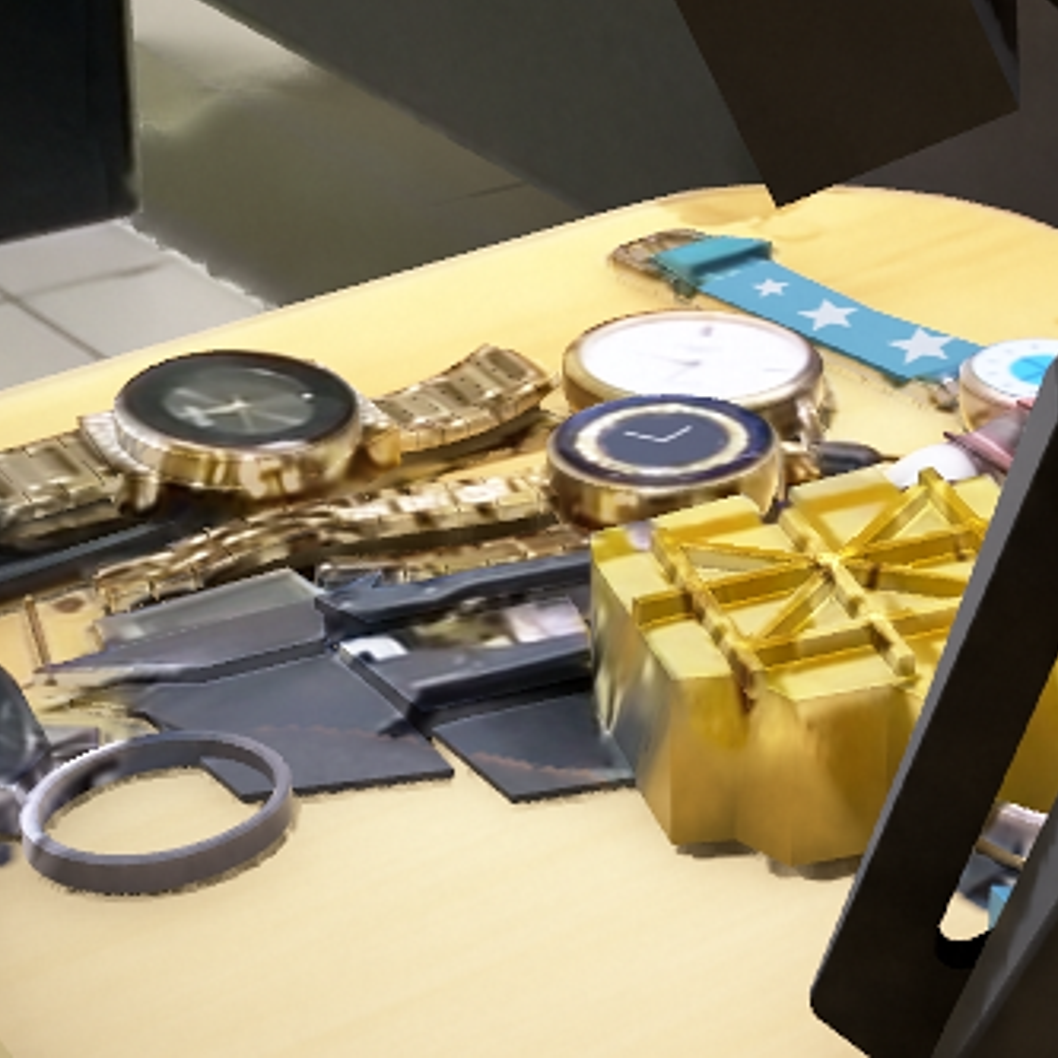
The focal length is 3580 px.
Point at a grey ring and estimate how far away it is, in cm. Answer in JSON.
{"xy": [230, 853], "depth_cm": 45.0}
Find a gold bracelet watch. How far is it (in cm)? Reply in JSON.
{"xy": [217, 440], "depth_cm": 52.8}
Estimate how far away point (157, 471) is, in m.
0.528
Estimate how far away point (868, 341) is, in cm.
59.8
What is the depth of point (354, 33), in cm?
120.8
